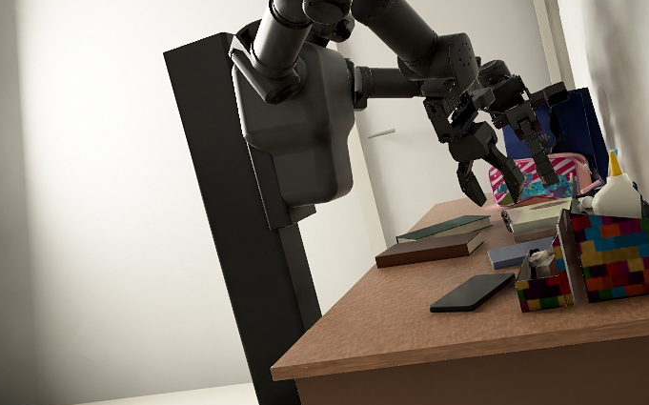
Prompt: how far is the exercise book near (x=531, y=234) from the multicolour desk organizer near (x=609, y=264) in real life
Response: 0.44 metres

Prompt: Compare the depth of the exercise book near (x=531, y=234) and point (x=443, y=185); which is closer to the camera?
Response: The exercise book near (x=531, y=234)

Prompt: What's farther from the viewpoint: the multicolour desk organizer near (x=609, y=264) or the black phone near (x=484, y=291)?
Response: The black phone

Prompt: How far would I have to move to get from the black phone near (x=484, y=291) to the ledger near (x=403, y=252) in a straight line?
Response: 0.36 metres

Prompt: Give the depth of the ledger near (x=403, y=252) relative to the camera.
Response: 1.21 metres

